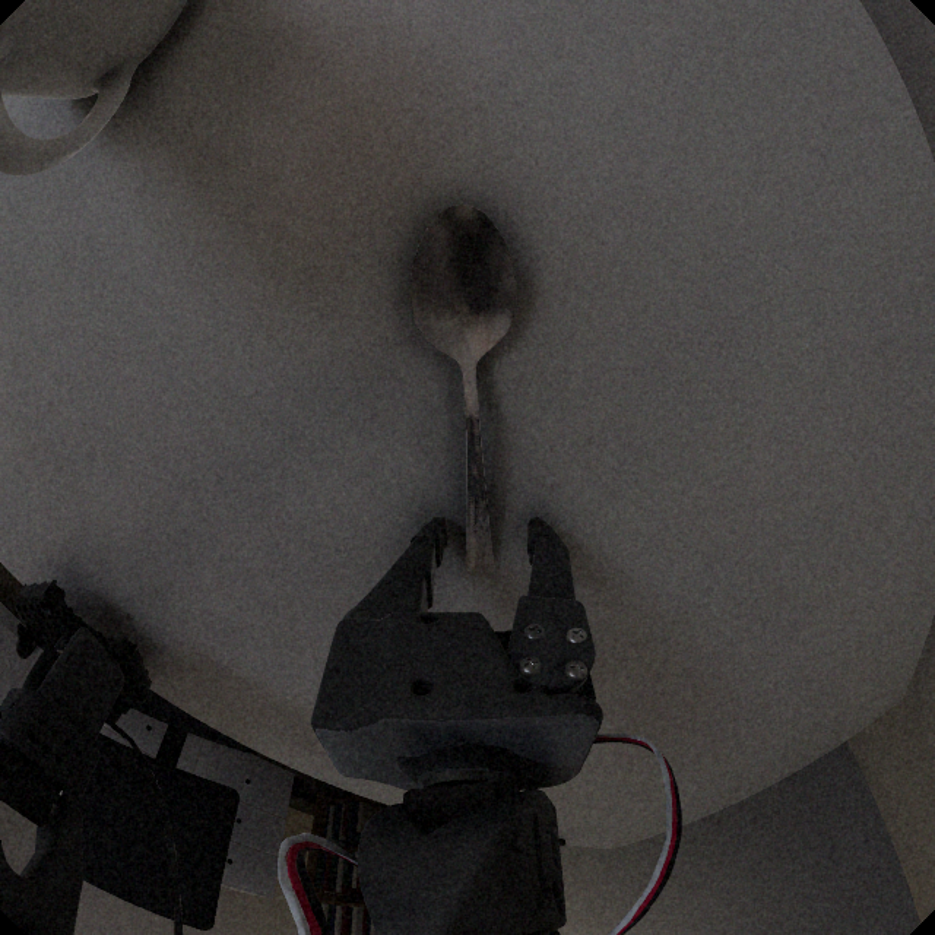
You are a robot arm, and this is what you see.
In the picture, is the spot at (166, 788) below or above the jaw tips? Below
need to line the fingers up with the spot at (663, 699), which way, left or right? Right
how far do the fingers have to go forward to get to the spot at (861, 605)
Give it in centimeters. 1.2 centimeters
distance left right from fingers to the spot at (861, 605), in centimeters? 29.9 centimeters to the right
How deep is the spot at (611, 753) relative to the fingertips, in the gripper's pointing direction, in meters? 0.011 meters
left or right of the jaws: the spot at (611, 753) Right
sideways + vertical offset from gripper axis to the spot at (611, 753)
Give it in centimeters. 11.6 centimeters to the right; 25.4 centimeters down
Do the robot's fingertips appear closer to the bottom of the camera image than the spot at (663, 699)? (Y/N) N
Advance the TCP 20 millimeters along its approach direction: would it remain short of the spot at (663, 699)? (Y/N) N
